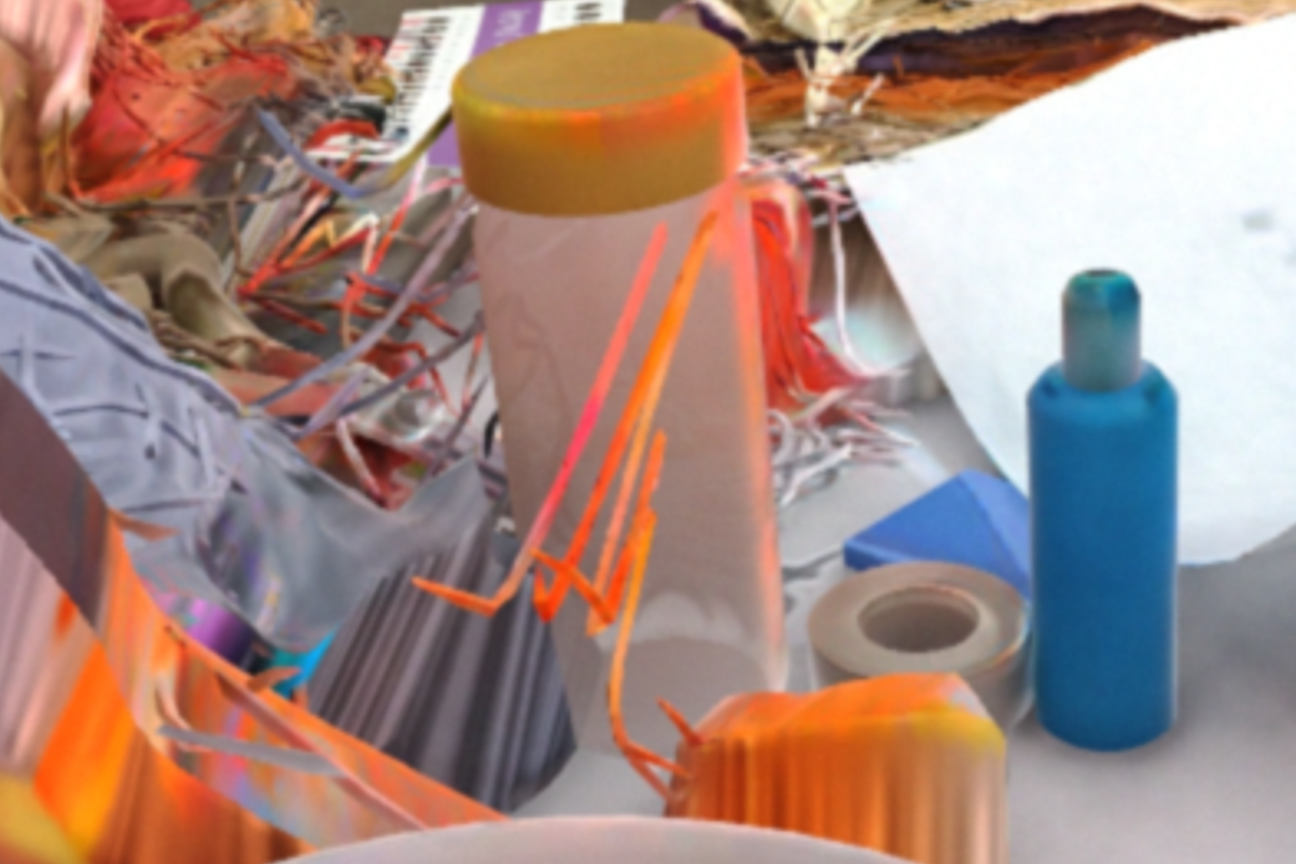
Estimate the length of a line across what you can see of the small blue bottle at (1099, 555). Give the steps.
Actual span ~ 2.9 cm
Endpoints: (1029, 555), (1176, 555)
Span in pixels = 1176 - 1029 = 147 px
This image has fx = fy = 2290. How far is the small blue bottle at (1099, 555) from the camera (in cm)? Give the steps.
Distance from the camera = focal length * actual span / span in pixels = 2290 * 2.9 / 147 = 45.2 cm
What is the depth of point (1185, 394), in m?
0.60
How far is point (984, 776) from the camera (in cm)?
40.5
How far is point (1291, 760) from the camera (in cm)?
46.9
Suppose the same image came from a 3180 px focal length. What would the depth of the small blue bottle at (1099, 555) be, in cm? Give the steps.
Distance from the camera = focal length * actual span / span in pixels = 3180 * 2.9 / 147 = 62.7 cm
